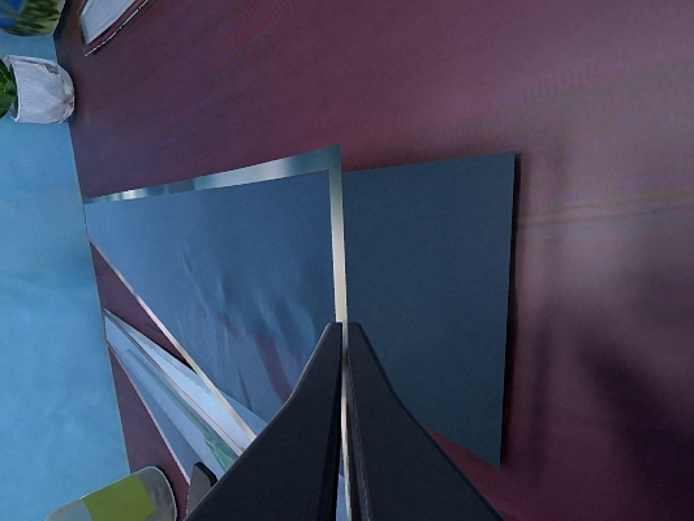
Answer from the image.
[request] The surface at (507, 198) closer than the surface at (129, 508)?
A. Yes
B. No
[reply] A
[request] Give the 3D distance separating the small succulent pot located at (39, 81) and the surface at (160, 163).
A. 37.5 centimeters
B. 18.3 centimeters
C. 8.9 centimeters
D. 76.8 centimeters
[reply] B
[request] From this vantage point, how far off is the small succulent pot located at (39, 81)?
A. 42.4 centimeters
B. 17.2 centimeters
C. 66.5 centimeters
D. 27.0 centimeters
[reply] A
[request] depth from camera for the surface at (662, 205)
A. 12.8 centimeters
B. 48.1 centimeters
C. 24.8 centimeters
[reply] A
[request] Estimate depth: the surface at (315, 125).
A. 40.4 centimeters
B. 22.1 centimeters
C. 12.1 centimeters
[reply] B
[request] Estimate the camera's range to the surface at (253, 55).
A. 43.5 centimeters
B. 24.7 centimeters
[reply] B
